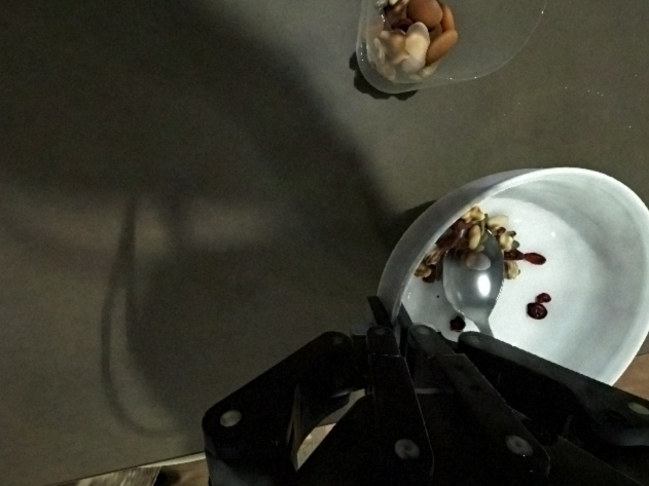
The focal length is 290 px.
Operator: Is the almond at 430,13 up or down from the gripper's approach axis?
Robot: It's up in the gripper's frame.
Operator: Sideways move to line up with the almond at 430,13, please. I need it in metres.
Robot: Looks like 0.026 m right.
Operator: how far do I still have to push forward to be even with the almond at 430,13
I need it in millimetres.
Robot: I'd say 36 mm.
